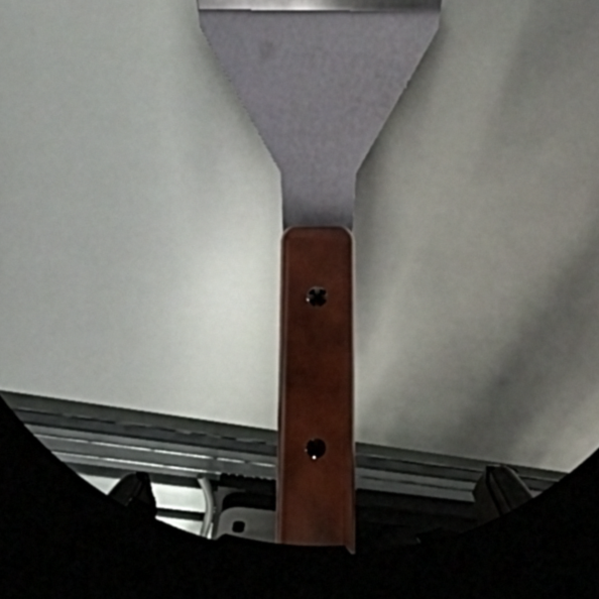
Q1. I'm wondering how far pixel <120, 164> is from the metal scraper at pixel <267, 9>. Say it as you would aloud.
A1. seven centimetres

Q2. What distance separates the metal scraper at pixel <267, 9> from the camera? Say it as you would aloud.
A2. fourteen centimetres

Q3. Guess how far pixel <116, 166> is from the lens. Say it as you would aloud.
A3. eighteen centimetres

